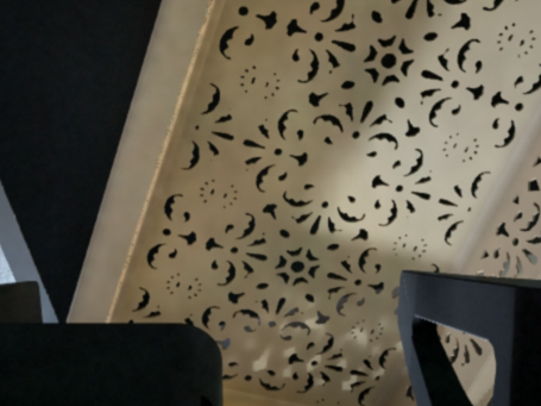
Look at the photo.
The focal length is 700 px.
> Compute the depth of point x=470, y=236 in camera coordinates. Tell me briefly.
Maybe 34.1 cm.
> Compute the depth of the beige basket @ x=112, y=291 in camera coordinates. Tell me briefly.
Maybe 27.7 cm.
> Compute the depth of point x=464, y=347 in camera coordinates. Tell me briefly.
Maybe 33.4 cm.
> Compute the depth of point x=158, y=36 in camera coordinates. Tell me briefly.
Maybe 23.5 cm.
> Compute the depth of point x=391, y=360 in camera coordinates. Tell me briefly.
Maybe 37.0 cm.
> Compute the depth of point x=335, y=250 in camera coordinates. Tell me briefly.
Maybe 33.6 cm.
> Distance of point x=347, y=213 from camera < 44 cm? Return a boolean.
true
